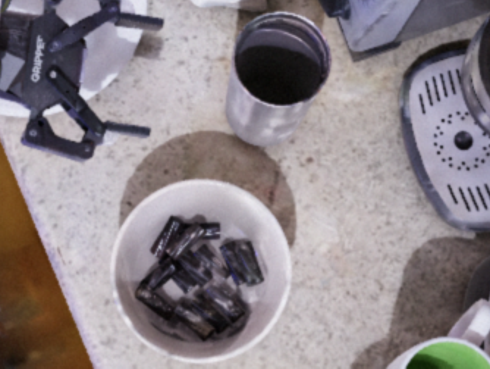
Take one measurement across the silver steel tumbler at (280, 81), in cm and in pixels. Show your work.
Real size ≈ 7.5 cm
Edges: (232, 57), (315, 99)
Size in pixels = sqrt((315 - 232)^2 + (99 - 57)^2) = 93 px
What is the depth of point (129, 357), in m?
1.325
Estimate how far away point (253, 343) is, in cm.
124.8
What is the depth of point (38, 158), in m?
1.363
